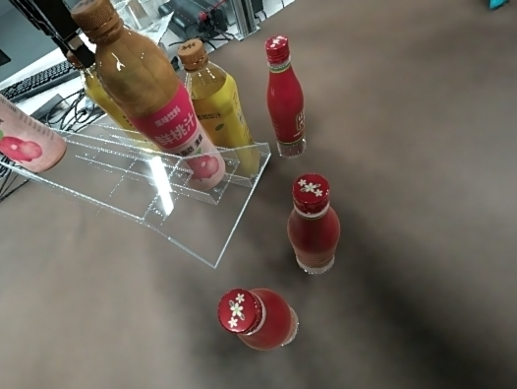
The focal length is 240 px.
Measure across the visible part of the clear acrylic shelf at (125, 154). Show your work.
Real size ≈ 34.6 cm
Endpoints: (58, 124), (245, 207)
Size in pixels = sqrt((245 - 58)^2 + (207 - 124)^2) = 205 px
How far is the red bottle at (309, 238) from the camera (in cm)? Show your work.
Real size ≈ 4.6 cm
Endpoints: (290, 240), (338, 237)
Size in pixels = sqrt((338 - 290)^2 + (240 - 237)^2) = 48 px
Distance = focal length * real size / size in pixels = 240 * 4.6 / 48 = 23.0 cm
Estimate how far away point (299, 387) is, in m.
0.273
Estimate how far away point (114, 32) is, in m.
0.177
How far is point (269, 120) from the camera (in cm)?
47.8
